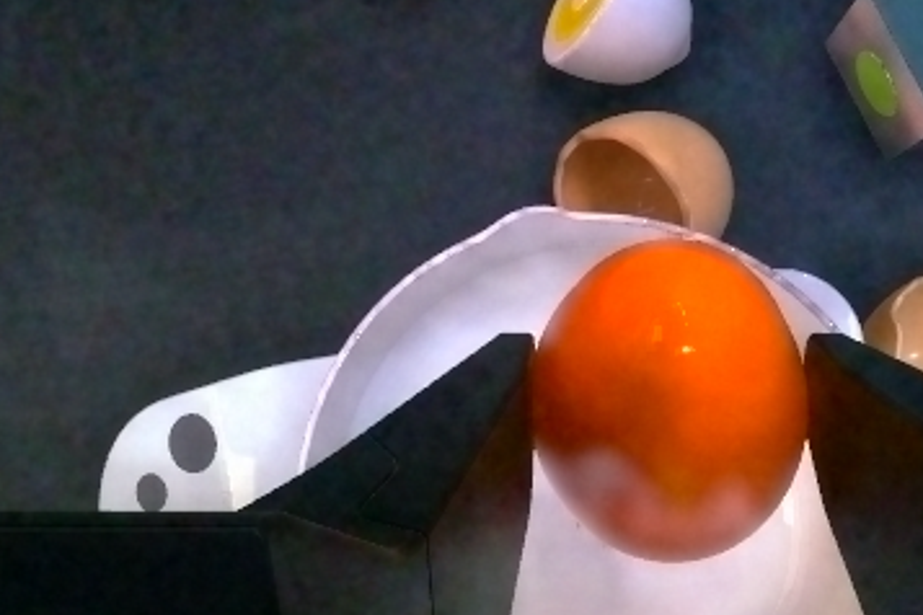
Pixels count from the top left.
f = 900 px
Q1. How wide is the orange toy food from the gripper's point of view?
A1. 3.0 cm

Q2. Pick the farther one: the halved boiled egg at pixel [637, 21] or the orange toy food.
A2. the halved boiled egg

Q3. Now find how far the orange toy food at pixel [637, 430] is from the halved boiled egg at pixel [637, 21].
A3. 14.5 cm

